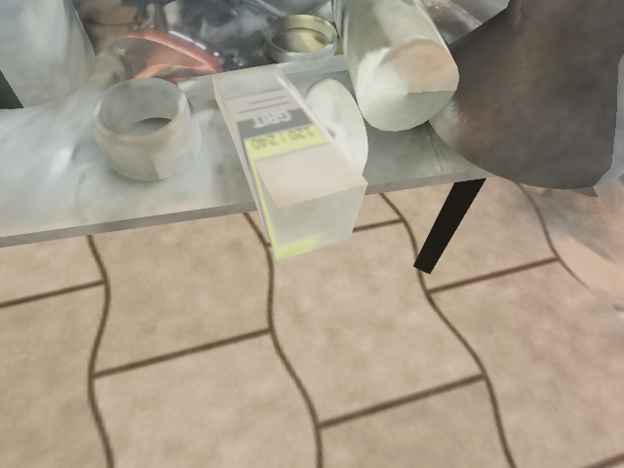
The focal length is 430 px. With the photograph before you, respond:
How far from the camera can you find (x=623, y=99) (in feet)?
0.966

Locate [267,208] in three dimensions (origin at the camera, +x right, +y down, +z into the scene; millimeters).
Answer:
(-27, -15, 260)

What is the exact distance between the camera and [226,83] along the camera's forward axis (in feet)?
1.087

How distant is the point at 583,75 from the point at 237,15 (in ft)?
1.017

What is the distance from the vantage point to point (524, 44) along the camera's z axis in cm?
29.7

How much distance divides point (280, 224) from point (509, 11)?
0.228m

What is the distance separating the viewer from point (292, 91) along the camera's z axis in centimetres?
31.9

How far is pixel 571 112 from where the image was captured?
0.293m

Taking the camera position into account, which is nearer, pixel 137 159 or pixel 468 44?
pixel 137 159

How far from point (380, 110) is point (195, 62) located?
17.3cm

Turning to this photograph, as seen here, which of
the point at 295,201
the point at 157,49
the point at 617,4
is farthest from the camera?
the point at 157,49

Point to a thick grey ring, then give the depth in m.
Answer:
(136,153), 0.296 m

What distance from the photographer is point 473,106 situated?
318 millimetres

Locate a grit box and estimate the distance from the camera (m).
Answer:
(318, 206), 0.244 m

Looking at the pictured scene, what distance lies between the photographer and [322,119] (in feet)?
1.070

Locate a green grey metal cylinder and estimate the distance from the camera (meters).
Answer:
[420,84], 0.309 meters

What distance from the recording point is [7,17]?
0.974 feet

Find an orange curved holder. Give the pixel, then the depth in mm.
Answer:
(160, 66), 380 mm

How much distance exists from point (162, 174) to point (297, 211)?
0.417 feet

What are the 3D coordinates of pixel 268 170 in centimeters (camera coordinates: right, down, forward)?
(-2.5, -3.7, 25.3)

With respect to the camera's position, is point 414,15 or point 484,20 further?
point 484,20
